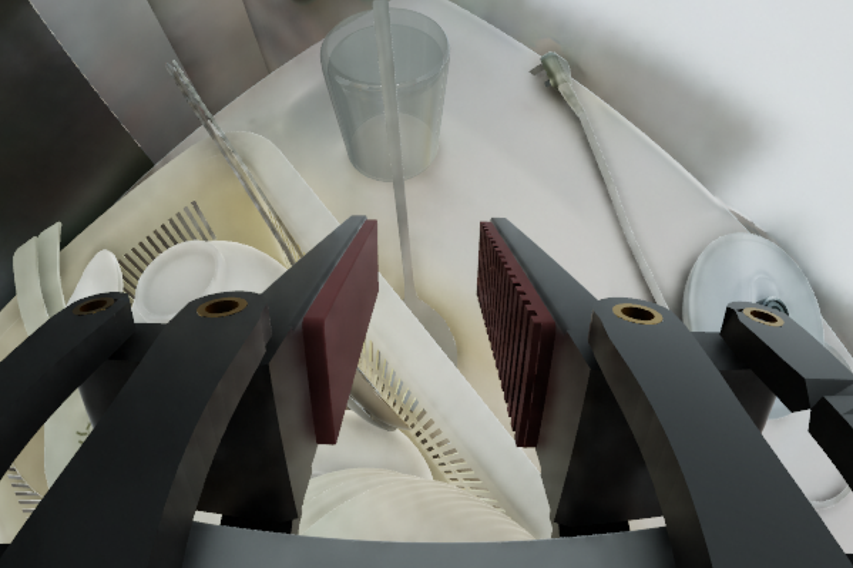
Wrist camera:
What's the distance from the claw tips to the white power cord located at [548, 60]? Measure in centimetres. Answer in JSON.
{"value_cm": 32.4}

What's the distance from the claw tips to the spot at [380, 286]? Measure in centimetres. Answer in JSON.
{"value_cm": 8.5}

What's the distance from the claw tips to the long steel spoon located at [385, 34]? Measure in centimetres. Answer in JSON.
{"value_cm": 17.3}

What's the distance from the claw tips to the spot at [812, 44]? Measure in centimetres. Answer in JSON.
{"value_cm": 29.3}

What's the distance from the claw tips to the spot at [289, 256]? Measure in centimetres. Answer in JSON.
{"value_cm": 13.2}

